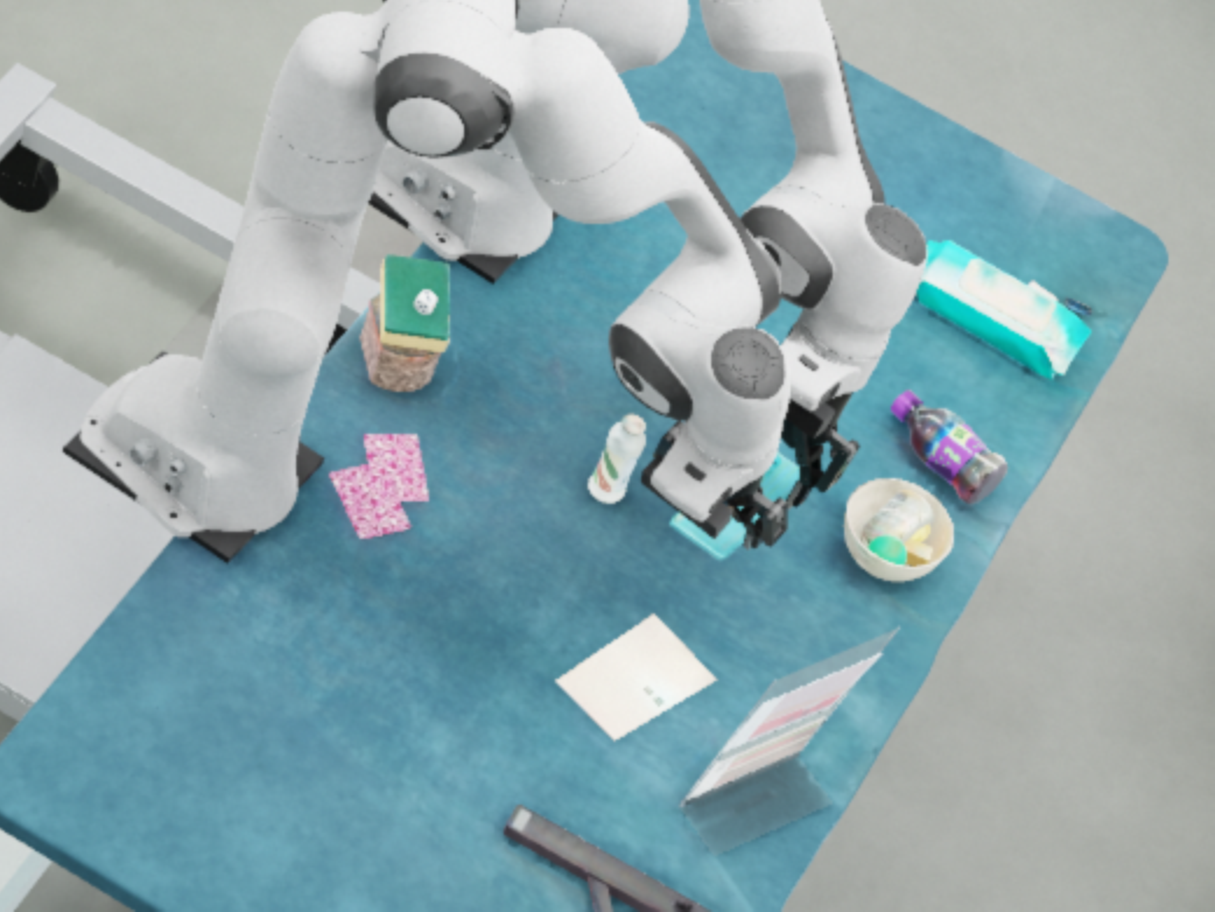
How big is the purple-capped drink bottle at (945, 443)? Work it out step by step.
Physical size ≈ 12.2 cm
Edges: (910, 410), (993, 489)
Size in pixels = √((993 - 910)² + (489 - 410)²) = 115 px
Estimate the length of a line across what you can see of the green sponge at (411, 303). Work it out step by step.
Physical size ≈ 7.2 cm
Edges: (380, 303), (449, 303)
Size in pixels = 449 - 380 = 69 px
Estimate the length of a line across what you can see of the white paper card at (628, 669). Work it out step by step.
Physical size ≈ 8.9 cm
Edges: (611, 642), (658, 713)
Size in pixels = √((658 - 611)² + (713 - 642)²) = 85 px
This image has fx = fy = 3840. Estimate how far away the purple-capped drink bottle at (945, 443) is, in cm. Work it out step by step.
Depth = focal length × physical size / size in pixels = 3840 × 12.2 / 115 = 407.4 cm
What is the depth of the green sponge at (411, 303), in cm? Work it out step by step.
Depth = focal length × physical size / size in pixels = 3840 × 7.2 / 69 = 400.7 cm
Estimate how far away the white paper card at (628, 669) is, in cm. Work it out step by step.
Depth = focal length × physical size / size in pixels = 3840 × 8.9 / 85 = 402.1 cm
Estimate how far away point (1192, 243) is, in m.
5.446
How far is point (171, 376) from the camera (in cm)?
377.5
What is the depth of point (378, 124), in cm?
330.1
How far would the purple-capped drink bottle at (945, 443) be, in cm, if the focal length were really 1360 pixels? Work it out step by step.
Depth = focal length × physical size / size in pixels = 1360 × 12.2 / 115 = 144.3 cm
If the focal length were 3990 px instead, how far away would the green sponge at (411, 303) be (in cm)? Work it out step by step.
Depth = focal length × physical size / size in pixels = 3990 × 7.2 / 69 = 416.3 cm
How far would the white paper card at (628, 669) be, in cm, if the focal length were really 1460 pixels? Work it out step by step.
Depth = focal length × physical size / size in pixels = 1460 × 8.9 / 85 = 152.9 cm
